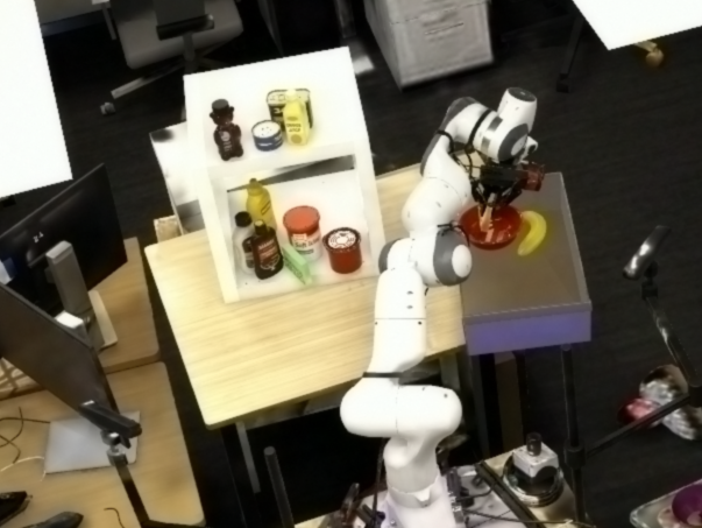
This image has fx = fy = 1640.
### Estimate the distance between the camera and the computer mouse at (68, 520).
Seen from the camera, the computer mouse at (68, 520) lies at a depth of 3.86 m.

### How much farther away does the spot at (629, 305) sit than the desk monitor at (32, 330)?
The depth of the spot at (629, 305) exceeds that of the desk monitor at (32, 330) by 1.42 m.

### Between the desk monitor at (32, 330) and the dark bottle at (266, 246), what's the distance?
A string stretched from the desk monitor at (32, 330) to the dark bottle at (266, 246) would measure 0.58 m.

